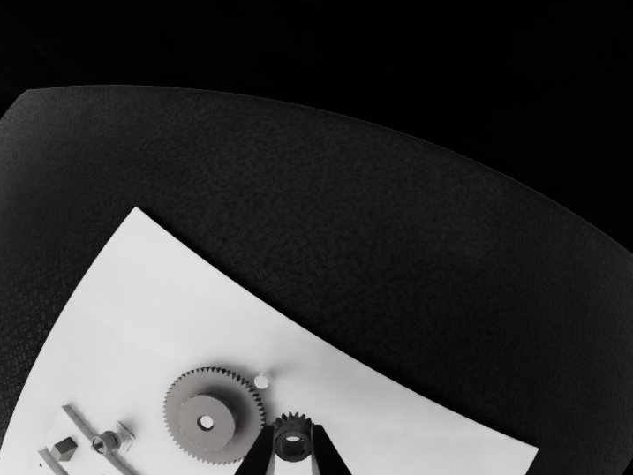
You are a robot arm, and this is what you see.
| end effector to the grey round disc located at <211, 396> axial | 3 centimetres |
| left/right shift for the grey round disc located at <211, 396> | left: 4 centimetres |
